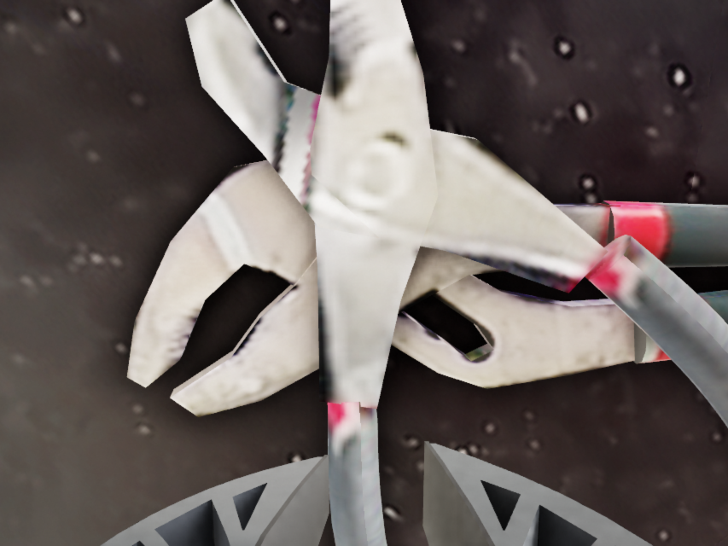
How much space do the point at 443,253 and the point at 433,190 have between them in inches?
0.64

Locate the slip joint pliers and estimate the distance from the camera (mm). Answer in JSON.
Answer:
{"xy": [371, 167], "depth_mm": 136}

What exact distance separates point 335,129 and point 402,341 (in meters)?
0.047

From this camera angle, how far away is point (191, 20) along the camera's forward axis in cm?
13.1

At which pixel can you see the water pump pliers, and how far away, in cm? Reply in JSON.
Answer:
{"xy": [258, 202], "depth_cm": 14.4}

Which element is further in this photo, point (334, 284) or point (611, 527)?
point (334, 284)

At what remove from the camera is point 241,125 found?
5.28 inches

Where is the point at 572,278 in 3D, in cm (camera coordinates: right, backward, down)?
(4.1, -14.2, 0.1)

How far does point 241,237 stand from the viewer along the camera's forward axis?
0.475ft

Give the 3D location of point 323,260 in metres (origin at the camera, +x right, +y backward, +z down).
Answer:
(-0.008, -0.140, -0.002)

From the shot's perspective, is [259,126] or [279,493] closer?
[279,493]

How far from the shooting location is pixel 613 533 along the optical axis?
86mm

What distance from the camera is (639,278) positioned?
0.138 meters

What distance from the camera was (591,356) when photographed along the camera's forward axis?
0.518ft

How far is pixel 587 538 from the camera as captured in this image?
0.282ft

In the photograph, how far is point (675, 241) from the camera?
15.0 centimetres

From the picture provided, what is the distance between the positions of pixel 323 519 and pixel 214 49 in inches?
3.35

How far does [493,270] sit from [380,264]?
0.085 ft
